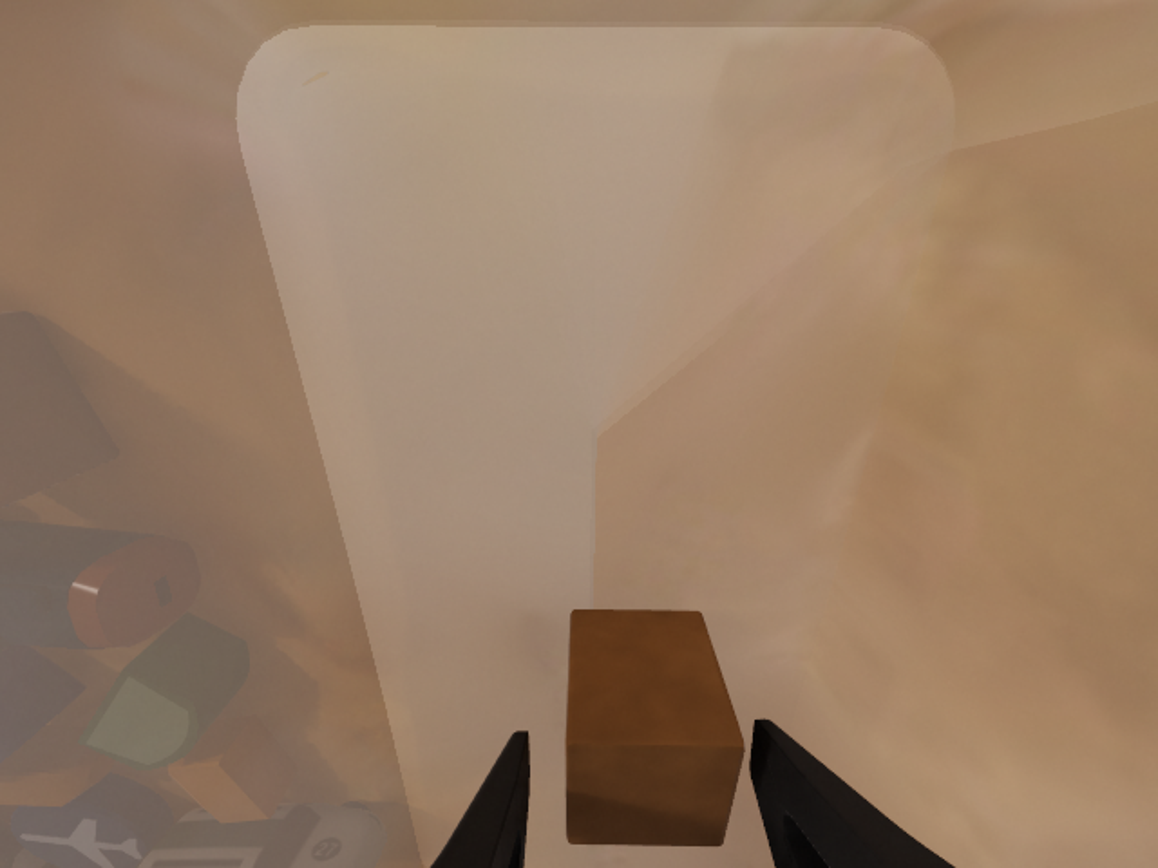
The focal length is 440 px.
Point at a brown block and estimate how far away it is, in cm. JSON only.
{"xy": [679, 787], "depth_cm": 7.5}
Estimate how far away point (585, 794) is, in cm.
7.6
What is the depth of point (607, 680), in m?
0.082
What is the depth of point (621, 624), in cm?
9.4
